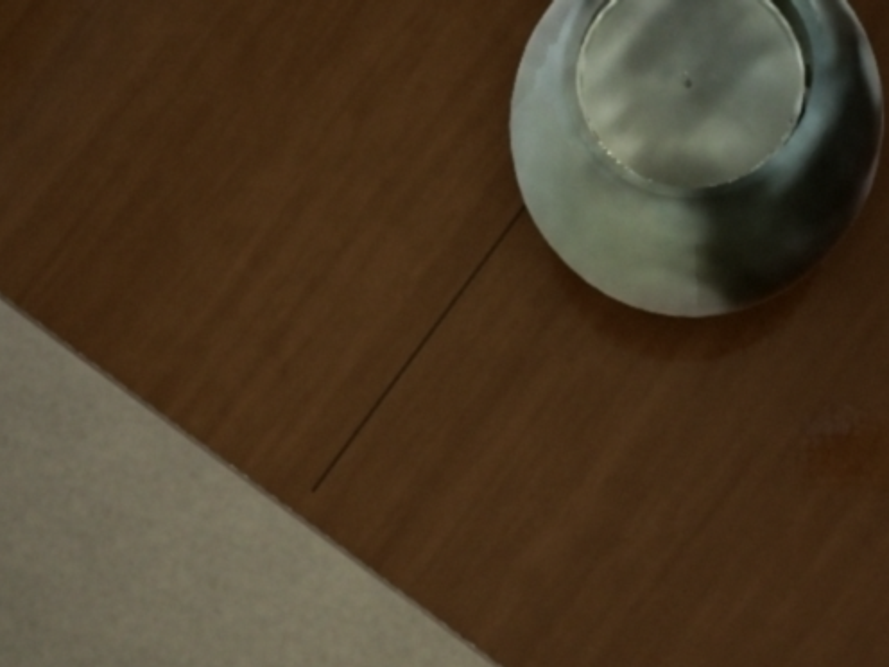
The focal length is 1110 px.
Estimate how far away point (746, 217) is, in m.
0.180
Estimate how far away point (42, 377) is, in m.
1.095
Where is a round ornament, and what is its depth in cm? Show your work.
Position in the image: (698, 92)
Endpoints: (577, 94), (802, 94)
Apparent size = 802 − 577 = 225 px
Physical size ≈ 3.6 cm
Distance from the camera = focal length × physical size ÷ apparent size = 1110 × 3.6 ÷ 225 = 17.8 cm
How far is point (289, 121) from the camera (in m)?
0.245
